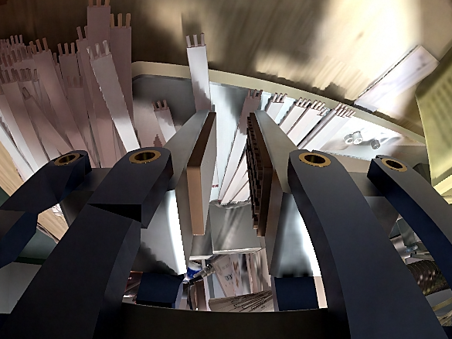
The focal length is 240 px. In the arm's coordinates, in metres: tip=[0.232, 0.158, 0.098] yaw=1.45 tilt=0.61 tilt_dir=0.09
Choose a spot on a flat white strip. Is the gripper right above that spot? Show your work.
Flat white strip: at (419, 57)
Where the gripper would land: (227, 115)
Error right in the picture ~ 0.105 m
Error up in the picture ~ 0.032 m
Picture right, in the arm's axes = (cos(yaw), sin(yaw)) = (cos(1.45), sin(1.45)) = (0.121, 0.993)
Picture up, in the arm's axes = (-sin(yaw), cos(yaw)) = (-0.993, 0.121)
Move = error right * picture right + error up * picture up = 0.105 * (0.121, 0.993) + 0.032 * (-0.993, 0.121) = (-0.019, 0.108) m
New position = tip + move = (0.232, 0.158) + (-0.019, 0.108) = (0.213, 0.266) m
Distance to move = sqrt((-0.019)**2 + 0.108**2) = 0.110 m
Lined up (within 0.02 m)? 0.110 >= 0.02, so no
